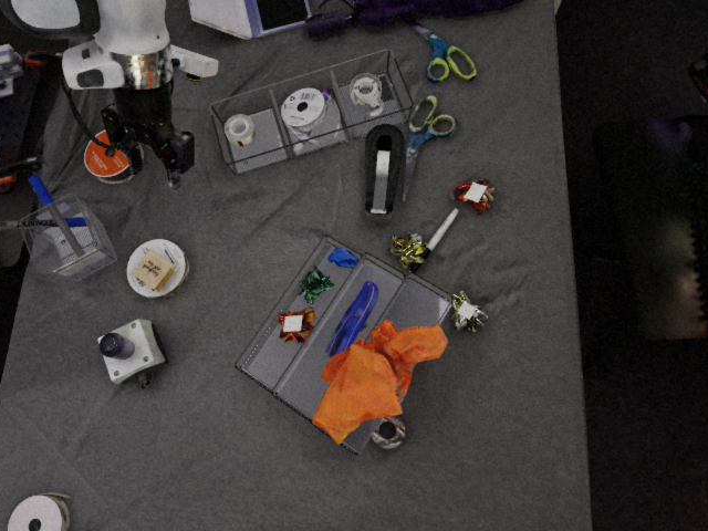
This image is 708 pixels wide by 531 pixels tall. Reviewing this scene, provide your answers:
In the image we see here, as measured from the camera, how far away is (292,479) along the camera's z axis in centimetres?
78.0

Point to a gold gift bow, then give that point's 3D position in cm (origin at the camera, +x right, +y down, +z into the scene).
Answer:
[403, 249], at (7.8, -2.6, 85.4)

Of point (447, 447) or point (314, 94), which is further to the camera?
point (314, 94)

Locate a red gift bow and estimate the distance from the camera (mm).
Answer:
(479, 188), 872 mm

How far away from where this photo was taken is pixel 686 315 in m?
1.081

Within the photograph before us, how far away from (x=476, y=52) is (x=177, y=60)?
1.833ft

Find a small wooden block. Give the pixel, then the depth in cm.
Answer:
(155, 277), 83.7 cm

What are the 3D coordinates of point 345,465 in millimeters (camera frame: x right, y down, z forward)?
(-13, 295, 783)

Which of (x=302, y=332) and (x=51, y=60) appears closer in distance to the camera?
(x=302, y=332)

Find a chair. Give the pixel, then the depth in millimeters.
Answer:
[701,239], 1130 millimeters

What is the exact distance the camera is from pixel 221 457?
794 millimetres

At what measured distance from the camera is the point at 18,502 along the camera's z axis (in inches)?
30.95

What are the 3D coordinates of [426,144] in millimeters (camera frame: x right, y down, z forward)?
(126, -212, 935)

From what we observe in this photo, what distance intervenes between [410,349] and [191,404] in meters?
0.362

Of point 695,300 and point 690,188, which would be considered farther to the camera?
point 690,188

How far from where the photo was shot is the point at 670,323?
1077 millimetres

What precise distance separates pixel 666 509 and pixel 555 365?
2.957ft

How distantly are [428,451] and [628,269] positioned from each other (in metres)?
0.642

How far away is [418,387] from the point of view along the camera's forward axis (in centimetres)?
81.2

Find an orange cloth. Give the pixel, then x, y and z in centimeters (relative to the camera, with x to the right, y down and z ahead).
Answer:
(371, 376), at (2.2, 14.5, 69.5)

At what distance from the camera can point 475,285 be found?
85.6 centimetres

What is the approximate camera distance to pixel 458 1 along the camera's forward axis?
97.1 cm
